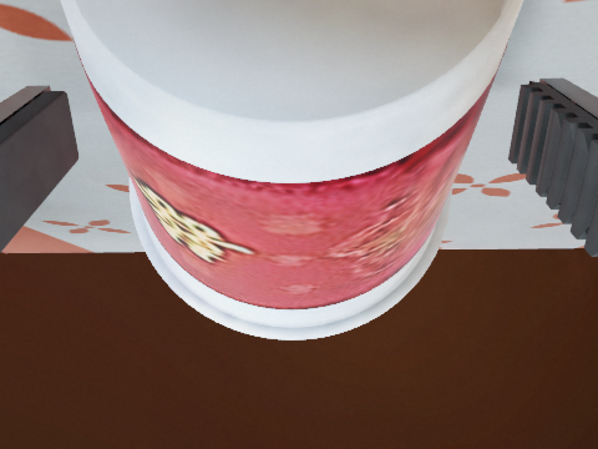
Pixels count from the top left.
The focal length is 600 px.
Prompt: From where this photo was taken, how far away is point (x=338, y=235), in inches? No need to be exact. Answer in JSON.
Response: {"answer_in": 3}

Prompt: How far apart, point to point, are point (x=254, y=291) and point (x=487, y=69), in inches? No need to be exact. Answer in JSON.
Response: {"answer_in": 2}

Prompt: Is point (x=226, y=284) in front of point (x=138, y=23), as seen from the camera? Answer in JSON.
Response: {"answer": false}

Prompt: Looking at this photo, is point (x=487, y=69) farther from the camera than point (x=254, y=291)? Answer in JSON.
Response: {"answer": false}

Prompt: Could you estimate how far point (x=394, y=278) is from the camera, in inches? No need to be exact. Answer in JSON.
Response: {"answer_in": 5}

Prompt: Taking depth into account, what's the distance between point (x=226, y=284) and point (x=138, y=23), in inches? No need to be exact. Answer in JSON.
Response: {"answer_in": 2}

